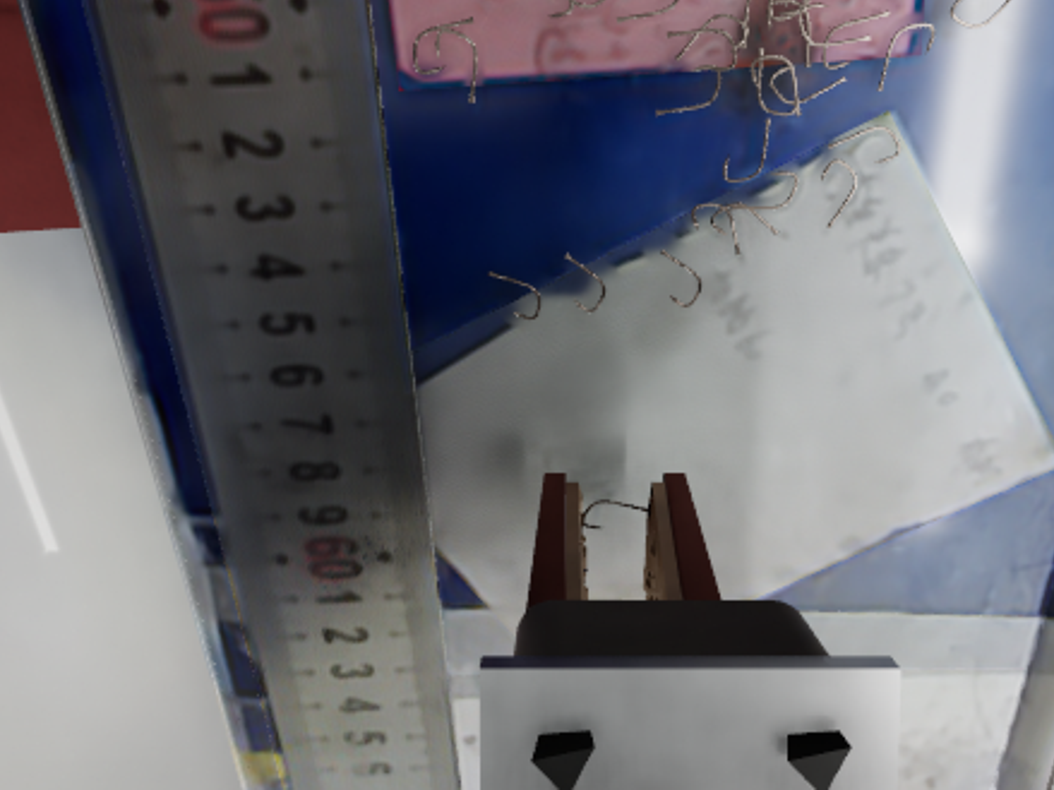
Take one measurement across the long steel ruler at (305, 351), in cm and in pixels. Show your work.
Real span ~ 4.1 cm
Opposite edges: (175, 367), (410, 340)
Apparent span = sqrt((410 - 175)**2 + (367 - 340)**2) = 237 px
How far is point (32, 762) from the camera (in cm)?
134.2
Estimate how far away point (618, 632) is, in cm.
7.1
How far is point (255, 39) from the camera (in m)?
0.136
